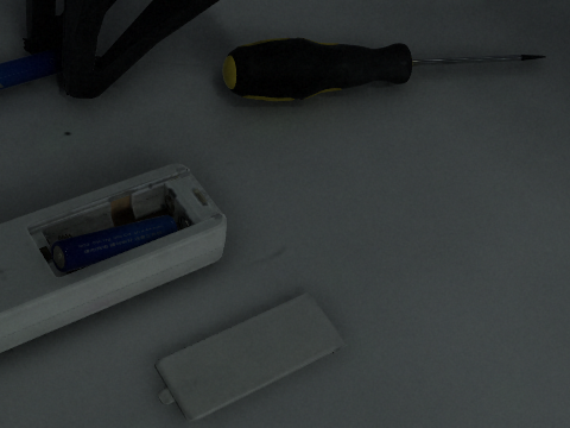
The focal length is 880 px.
Give me the range from the camera to point 486,208. (Unit: cm) Reply in plain English. Answer: Point 486,208 lies at roughly 35cm from the camera.
In three-dimensional space, how far apart are point 176,391 and point 314,148 in cm? Reply in plain English. Answer: The estimated distance from point 314,148 to point 176,391 is 13cm.
Is point 203,372 more distant from the camera than 50cm? Answer: No.
How far off is point 486,208 from point 277,99 in cm? Reply in plain English. Answer: The distance from point 277,99 to point 486,208 is 10cm.
